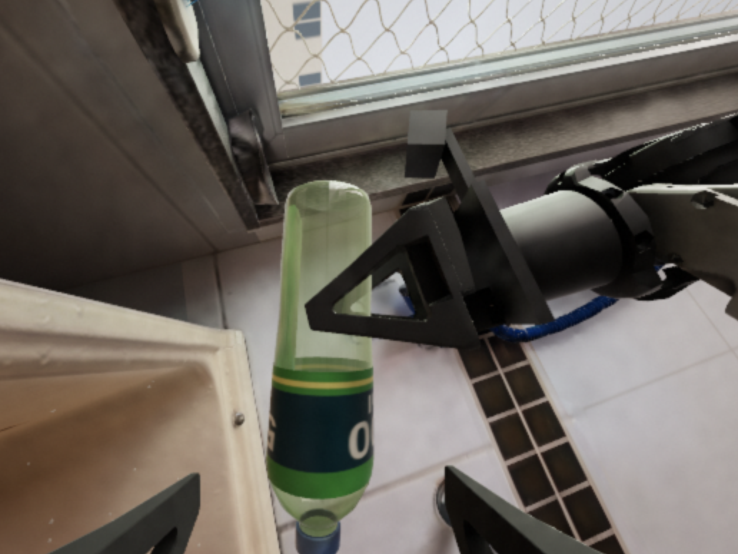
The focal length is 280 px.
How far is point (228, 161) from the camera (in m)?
0.239
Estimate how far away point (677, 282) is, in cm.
15.0
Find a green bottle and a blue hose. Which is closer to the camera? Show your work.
Green bottle: at (333, 420), depth: about 13.6 cm
Blue hose: at (575, 315), depth: about 39.0 cm
Comparison: 13.6 < 39.0
Answer: green bottle
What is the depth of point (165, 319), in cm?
23.1
